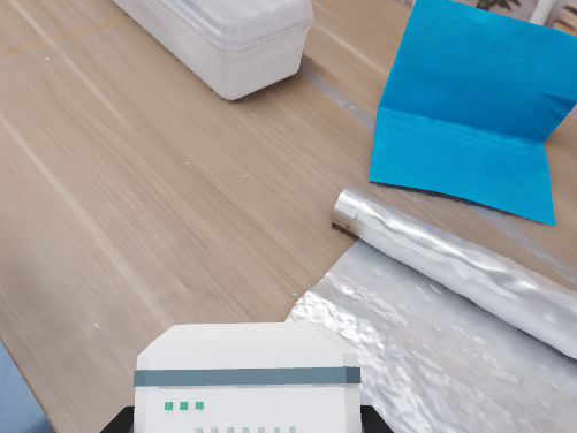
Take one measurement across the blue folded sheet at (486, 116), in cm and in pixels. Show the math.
Actual size ≈ 19.9 cm
Opposite edges: (463, 197), (514, 18)
Size in pixels = √((514 - 463)² + (197 - 18)²) = 186 px
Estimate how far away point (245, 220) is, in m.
0.51
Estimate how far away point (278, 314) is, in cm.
45.3
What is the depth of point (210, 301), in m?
0.45
